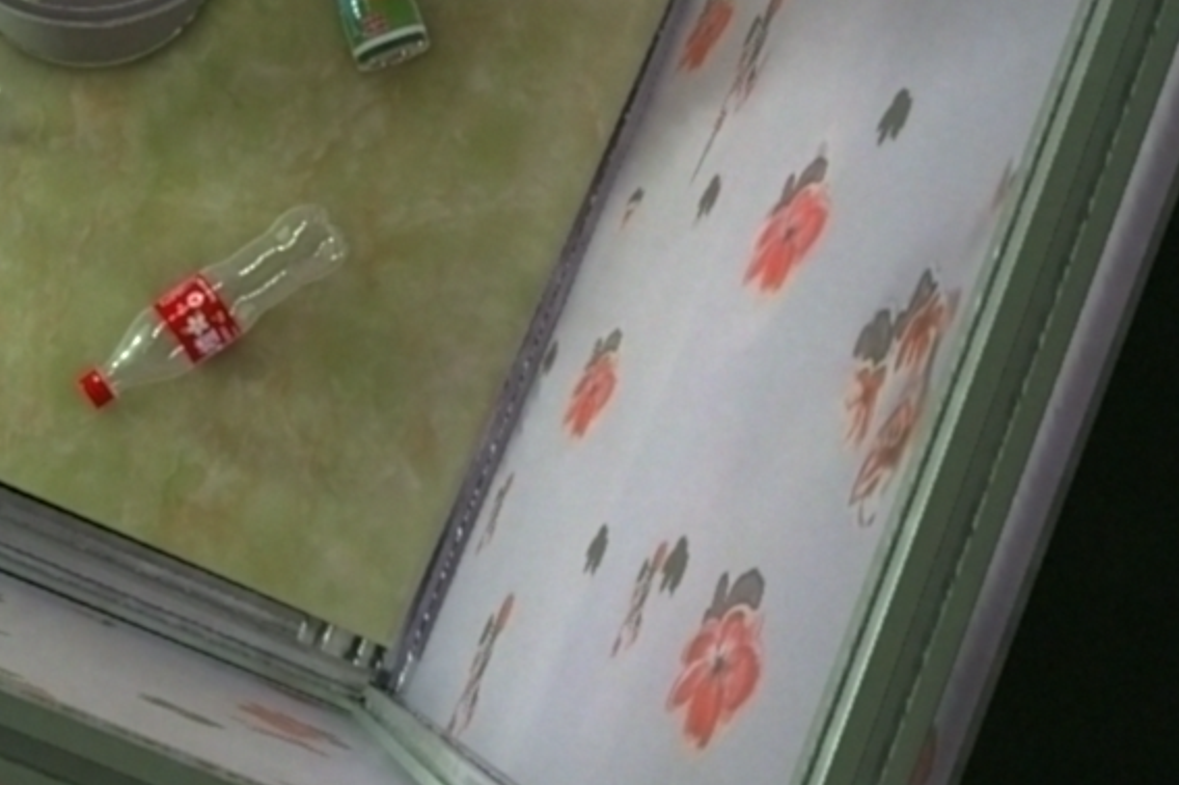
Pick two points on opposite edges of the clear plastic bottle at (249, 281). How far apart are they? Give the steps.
True size ~ 22.4 cm
Opposite edges: (100, 386), (333, 224)
Size in pixels = sqrt((333 - 100)**2 + (386 - 224)**2) = 284 px
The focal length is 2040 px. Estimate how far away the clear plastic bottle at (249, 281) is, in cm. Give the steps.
Depth = focal length * true size / size in pixels = 2040 * 22.4 / 284 = 160.9 cm
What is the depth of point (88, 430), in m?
1.64
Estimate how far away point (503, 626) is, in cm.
143.4
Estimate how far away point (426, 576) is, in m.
1.67
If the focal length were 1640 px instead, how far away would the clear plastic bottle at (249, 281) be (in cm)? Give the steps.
Depth = focal length * true size / size in pixels = 1640 * 22.4 / 284 = 129.4 cm
